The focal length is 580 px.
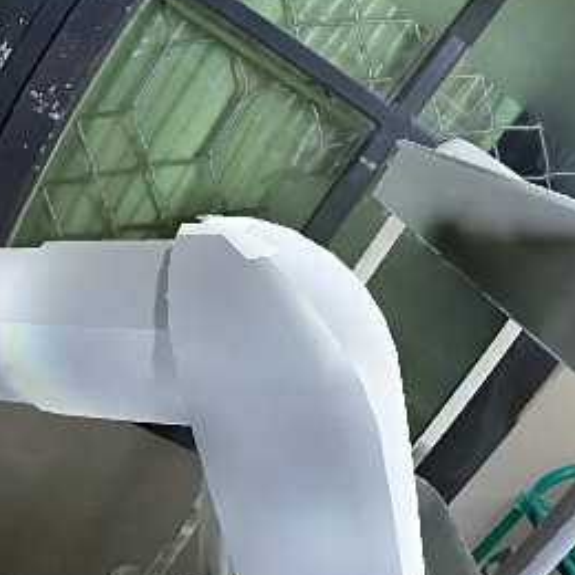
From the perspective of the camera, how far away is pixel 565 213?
0.21 metres

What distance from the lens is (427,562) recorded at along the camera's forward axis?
1.809ft

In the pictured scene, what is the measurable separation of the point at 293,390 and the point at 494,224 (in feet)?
0.81

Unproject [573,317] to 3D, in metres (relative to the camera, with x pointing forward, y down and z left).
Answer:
(0.185, 0.011, -0.099)

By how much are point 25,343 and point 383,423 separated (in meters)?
0.03

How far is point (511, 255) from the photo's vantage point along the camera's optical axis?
9.40 inches

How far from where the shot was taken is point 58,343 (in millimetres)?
47

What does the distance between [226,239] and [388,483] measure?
2.4 cm

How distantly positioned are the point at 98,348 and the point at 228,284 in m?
0.01

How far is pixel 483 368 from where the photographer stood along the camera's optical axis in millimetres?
570

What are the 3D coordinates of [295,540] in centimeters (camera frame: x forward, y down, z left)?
(4.8, 2.2, 0.0)

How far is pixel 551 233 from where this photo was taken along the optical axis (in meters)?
0.22

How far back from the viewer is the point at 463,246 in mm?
286

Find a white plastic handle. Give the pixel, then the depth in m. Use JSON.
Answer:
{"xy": [337, 505], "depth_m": 0.046}

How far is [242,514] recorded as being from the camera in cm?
4.8
